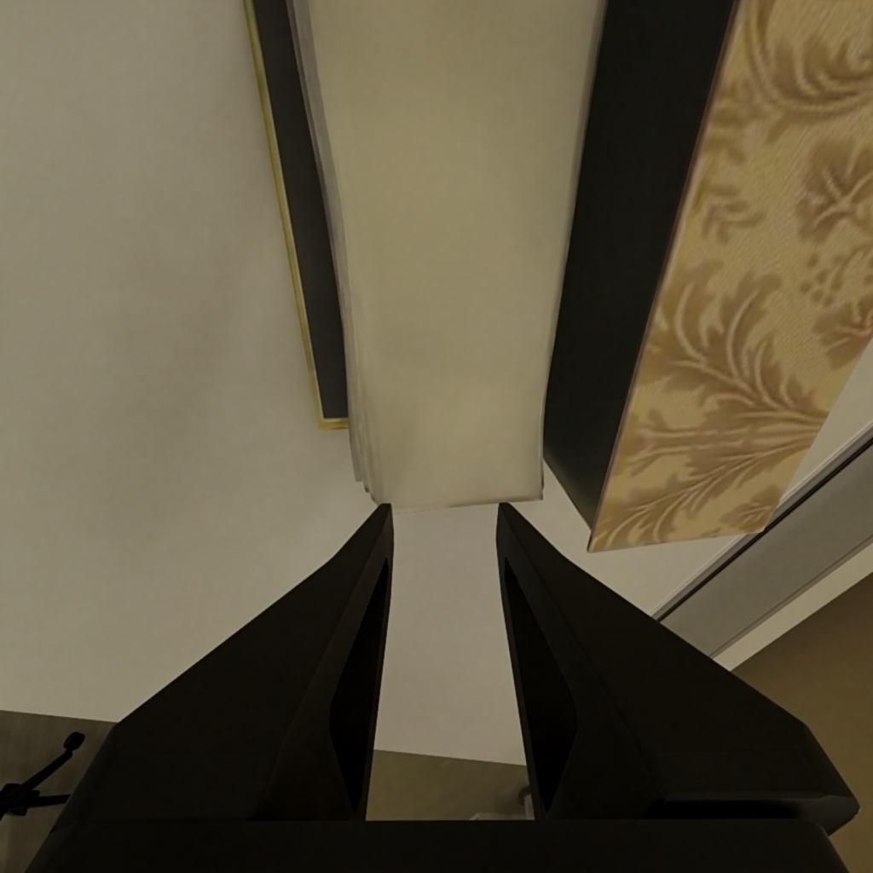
[INFO] the grey cable cover at pixel (x=821, y=525) L-R distance from jaws: 34 cm right.
[INFO] L/R offset from the jaws to the point at (x=681, y=383): 8 cm right.
[INFO] TCP centering move for the point at (x=437, y=345): 0 cm left; 3 cm up.
